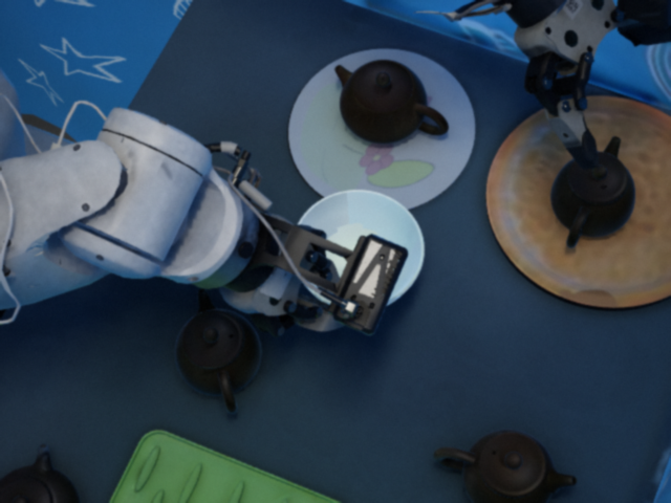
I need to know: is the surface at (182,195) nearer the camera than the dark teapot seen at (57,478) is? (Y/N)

Y.

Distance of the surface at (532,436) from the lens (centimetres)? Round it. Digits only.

102

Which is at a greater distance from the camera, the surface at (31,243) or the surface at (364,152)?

surface at (364,152)

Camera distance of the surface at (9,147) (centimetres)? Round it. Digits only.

108

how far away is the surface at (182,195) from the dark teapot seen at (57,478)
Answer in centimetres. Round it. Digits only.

34

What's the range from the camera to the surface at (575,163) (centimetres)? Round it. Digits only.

110

